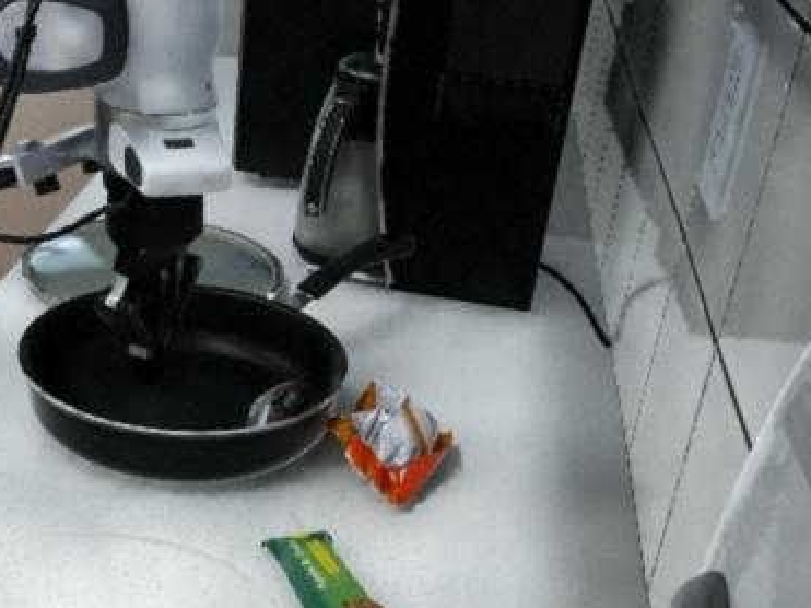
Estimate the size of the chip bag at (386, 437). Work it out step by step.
Actual span ≈ 7.8 cm
Edges: (356, 409), (428, 475)
Span in the image = √((428 − 356)² + (475 − 409)²) = 98 px
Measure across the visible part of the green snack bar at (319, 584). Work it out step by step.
Actual span ≈ 4.0 cm
Edges: (299, 600), (345, 566)
Span in the image = √((345 − 299)² + (600 − 566)²) = 57 px
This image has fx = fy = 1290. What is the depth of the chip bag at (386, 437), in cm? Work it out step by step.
Distance = focal length × actual span ÷ span in the image = 1290 × 7.8 ÷ 98 = 102.7 cm
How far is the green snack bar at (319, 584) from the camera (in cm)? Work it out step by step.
Distance = focal length × actual span ÷ span in the image = 1290 × 4.0 ÷ 57 = 90.5 cm
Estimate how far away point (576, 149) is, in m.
1.890
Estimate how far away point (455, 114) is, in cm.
128.7
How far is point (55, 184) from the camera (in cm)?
95.5
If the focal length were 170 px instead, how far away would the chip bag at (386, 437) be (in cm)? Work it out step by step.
Distance = focal length × actual span ÷ span in the image = 170 × 7.8 ÷ 98 = 13.5 cm
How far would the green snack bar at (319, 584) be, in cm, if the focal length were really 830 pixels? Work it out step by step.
Distance = focal length × actual span ÷ span in the image = 830 × 4.0 ÷ 57 = 58.2 cm
